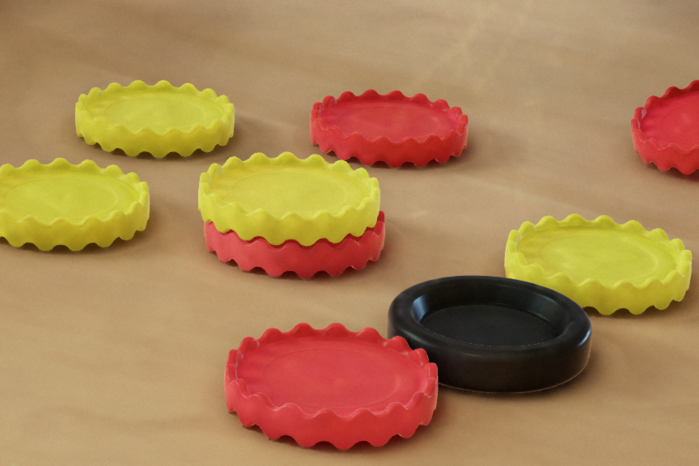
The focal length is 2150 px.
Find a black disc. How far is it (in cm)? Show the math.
Position in the image: (548, 328)
Edge pixels: (386, 324), (591, 344)
Apparent size = sqrt((591 - 386)^2 + (344 - 324)^2) = 206 px
True size: about 3.1 cm
Depth = focal length * true size / apparent size = 2150 * 3.1 / 206 = 32.4 cm
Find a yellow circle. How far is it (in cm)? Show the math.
Position in the image: (278, 190)
Edge pixels: (198, 196), (380, 201)
Apparent size = sqrt((380 - 198)^2 + (201 - 196)^2) = 182 px
True size: about 3.1 cm
Depth = focal length * true size / apparent size = 2150 * 3.1 / 182 = 36.6 cm
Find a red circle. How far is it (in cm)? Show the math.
Position in the image: (347, 370)
Edge pixels: (224, 386), (437, 386)
Apparent size = 437 - 224 = 213 px
True size: about 3.1 cm
Depth = focal length * true size / apparent size = 2150 * 3.1 / 213 = 31.3 cm
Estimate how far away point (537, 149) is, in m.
0.43
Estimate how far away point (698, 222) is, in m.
0.40
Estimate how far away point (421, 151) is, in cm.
41.6
